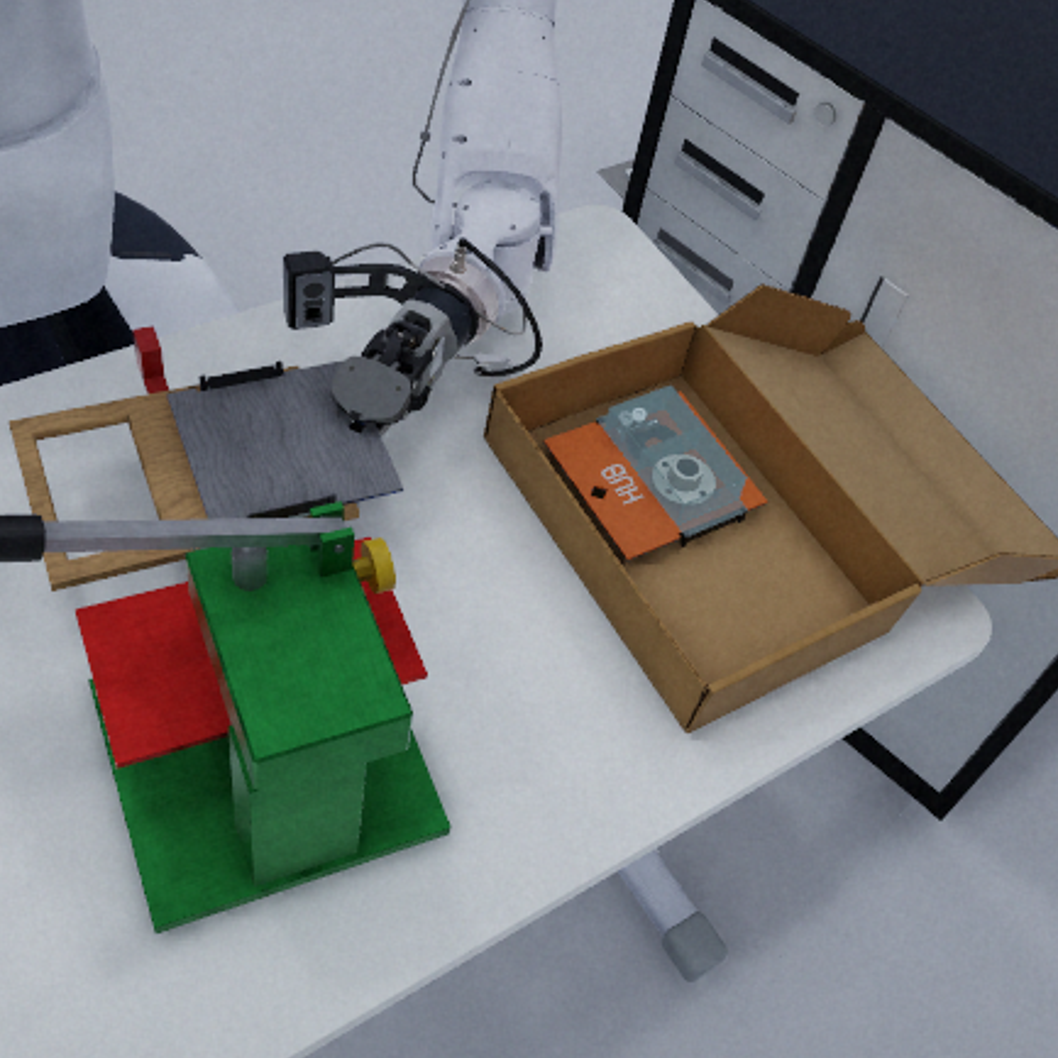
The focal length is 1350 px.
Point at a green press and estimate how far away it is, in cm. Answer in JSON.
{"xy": [238, 722], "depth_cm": 76.4}
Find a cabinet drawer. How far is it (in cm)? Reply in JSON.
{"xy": [695, 157], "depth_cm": 144.8}
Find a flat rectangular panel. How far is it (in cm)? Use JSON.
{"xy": [240, 423], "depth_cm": 101.9}
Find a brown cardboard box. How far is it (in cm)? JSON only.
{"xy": [809, 565], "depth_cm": 112.1}
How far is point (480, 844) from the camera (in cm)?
93.3
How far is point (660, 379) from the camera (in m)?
1.222
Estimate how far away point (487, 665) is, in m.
1.021
